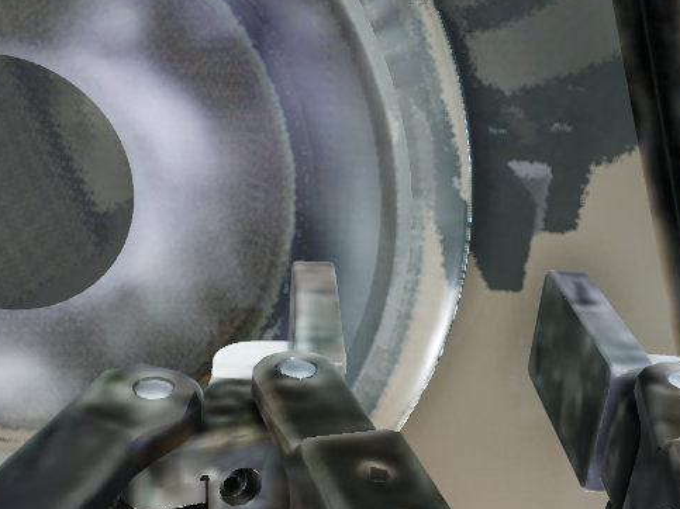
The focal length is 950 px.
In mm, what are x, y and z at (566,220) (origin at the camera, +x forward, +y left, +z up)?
(185, -43, 6)

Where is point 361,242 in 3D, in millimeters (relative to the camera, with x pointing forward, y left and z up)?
(191, -4, 2)

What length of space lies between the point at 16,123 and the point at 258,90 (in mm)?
52

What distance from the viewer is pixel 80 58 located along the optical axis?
19.3cm

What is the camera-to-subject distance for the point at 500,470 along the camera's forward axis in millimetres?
206

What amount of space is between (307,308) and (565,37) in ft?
0.23

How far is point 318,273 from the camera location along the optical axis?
15.9cm

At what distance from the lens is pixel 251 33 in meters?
0.19

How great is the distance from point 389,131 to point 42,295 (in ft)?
0.30

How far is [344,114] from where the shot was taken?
0.600ft

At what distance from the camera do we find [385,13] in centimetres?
16.4

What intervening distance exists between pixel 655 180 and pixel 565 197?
0.02 meters

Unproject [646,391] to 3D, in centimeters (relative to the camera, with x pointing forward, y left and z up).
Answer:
(12.6, -4.0, -1.8)

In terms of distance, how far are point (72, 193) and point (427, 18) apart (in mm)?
86

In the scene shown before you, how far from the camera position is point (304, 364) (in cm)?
12.4

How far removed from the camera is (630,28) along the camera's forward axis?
0.563 feet

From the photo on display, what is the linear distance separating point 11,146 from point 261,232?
0.182 ft

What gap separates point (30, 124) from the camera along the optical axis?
0.20 metres
